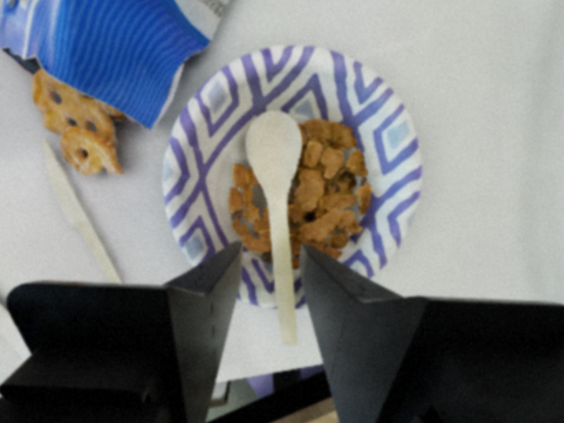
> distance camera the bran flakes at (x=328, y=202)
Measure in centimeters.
The estimated depth of the bran flakes at (x=328, y=202) from the camera is 15.8 centimeters.
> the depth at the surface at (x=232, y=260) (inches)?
Relative to the camera, the surface at (x=232, y=260) sits at a depth of 3.2 inches.
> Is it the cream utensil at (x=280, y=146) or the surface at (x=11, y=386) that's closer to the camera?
Measured from the camera, the closer of the cream utensil at (x=280, y=146) and the surface at (x=11, y=386) is the surface at (x=11, y=386).
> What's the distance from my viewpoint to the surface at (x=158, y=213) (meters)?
Seen from the camera, the surface at (x=158, y=213) lies at a depth of 0.163 meters.
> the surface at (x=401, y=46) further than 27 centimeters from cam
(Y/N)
N.
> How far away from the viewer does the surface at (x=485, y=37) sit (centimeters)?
The z-distance from the camera to the surface at (x=485, y=37) is 17.4 centimeters.
